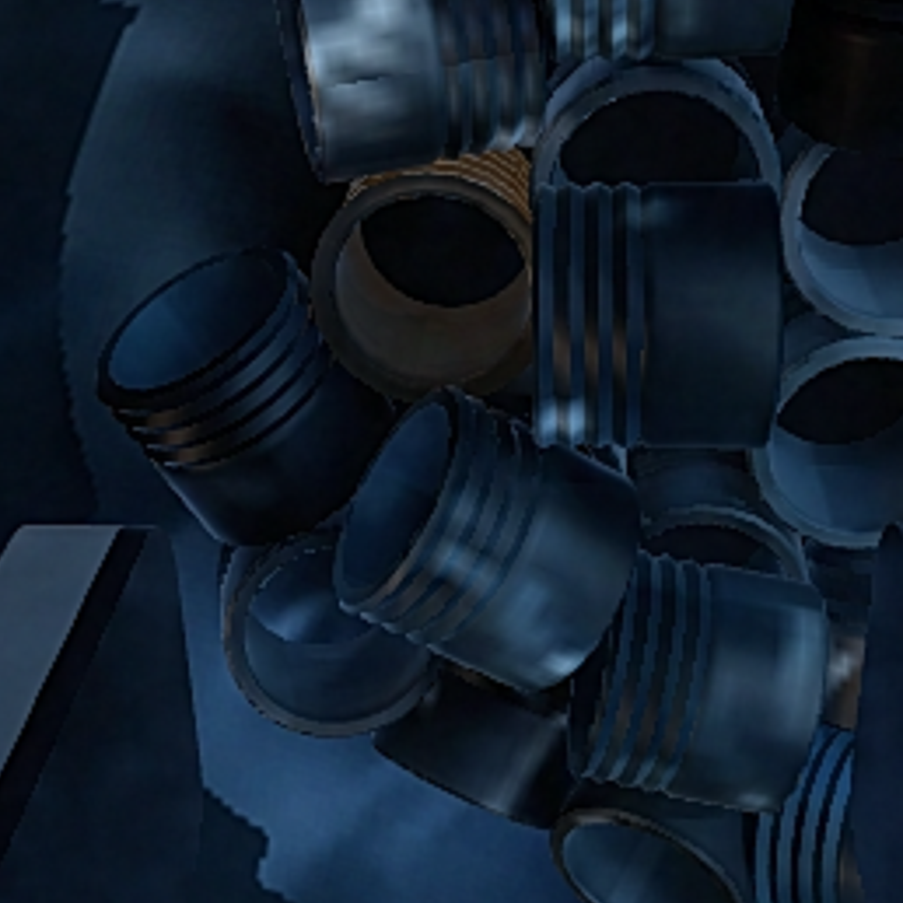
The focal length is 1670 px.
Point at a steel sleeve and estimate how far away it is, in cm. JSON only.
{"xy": [635, 337], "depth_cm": 16.6}
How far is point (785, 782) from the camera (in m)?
0.192
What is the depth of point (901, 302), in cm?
19.8
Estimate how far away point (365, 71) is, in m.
0.172
